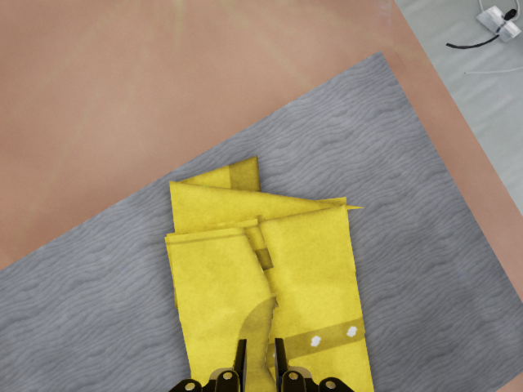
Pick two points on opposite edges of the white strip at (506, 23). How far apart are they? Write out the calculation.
True size ≈ 19.0 cm
Endpoints: (489, 8), (518, 34)
Size in pixels = sqrt((518 - 489)^2 + (34 - 8)^2) = 39 px
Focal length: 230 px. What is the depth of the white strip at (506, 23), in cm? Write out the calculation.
Depth = focal length * true size / size in pixels = 230 * 19.0 / 39 = 112.1 cm
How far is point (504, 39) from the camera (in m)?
1.142
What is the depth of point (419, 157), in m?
0.234
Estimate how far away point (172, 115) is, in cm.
30.4
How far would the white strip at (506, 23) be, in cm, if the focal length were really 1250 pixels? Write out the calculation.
Depth = focal length * true size / size in pixels = 1250 * 19.0 / 39 = 609.0 cm
